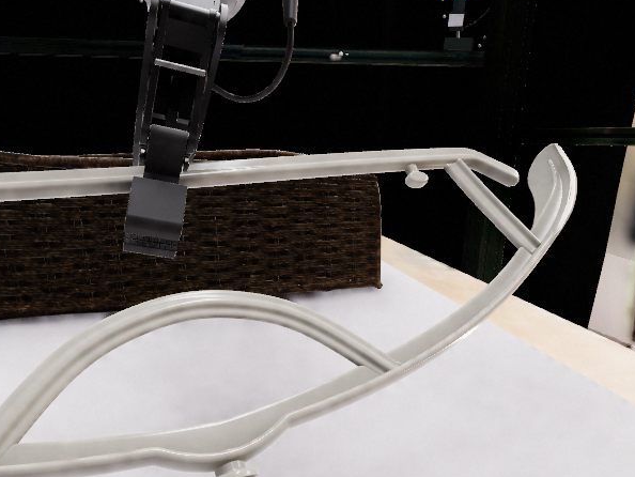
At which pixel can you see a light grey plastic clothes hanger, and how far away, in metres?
(0, 452), 0.101 metres

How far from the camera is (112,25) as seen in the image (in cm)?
142.7

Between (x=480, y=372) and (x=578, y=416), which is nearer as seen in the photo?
(x=578, y=416)

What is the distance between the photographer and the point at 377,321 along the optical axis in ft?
1.206

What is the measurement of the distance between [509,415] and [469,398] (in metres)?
0.020

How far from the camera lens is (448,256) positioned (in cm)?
173.7

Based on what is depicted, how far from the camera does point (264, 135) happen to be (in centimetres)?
146.0

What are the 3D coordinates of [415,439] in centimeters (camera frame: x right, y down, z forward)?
(4.3, 9.3, 22.7)

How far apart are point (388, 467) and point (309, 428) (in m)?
0.041

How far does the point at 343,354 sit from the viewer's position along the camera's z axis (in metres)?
0.154

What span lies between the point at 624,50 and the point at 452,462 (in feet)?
5.006

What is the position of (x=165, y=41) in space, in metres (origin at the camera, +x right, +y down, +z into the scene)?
(-0.050, -0.064, 0.148)

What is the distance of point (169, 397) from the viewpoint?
244 millimetres

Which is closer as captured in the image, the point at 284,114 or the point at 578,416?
the point at 578,416

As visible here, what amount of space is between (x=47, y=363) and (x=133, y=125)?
5.018 feet

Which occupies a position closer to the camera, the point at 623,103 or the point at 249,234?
the point at 249,234

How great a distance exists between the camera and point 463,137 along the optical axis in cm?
165.8

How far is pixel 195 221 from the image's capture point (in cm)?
35.6
